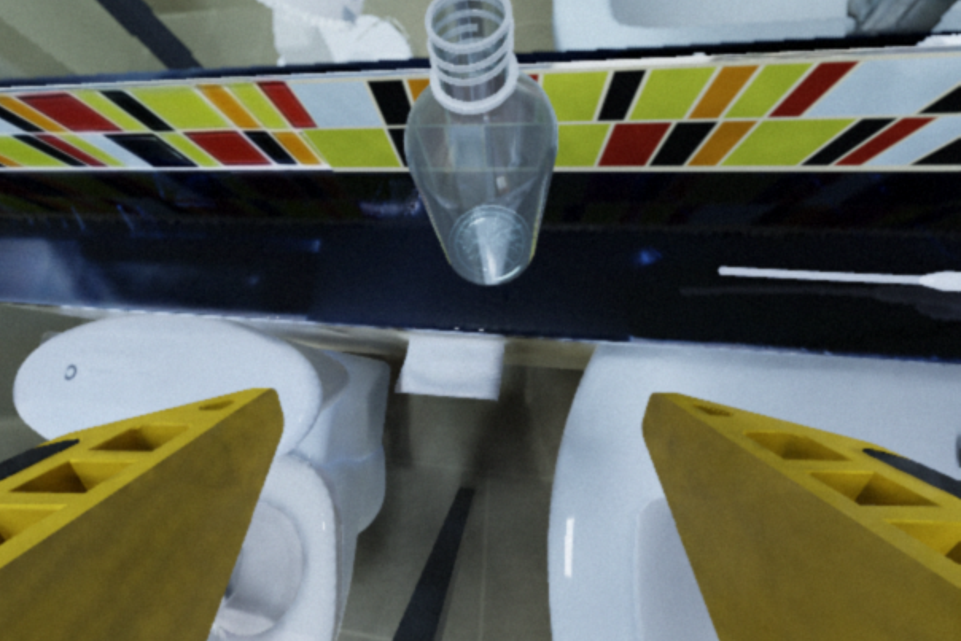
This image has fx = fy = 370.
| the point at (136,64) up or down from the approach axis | up |
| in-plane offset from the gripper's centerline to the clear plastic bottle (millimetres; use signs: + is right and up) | (+10, +66) |
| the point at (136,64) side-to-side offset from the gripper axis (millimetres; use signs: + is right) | -185 |
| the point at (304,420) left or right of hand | left |
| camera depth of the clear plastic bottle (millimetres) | 127 |
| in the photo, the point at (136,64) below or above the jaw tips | above |
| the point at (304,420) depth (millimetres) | 418 |
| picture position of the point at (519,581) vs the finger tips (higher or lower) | lower |
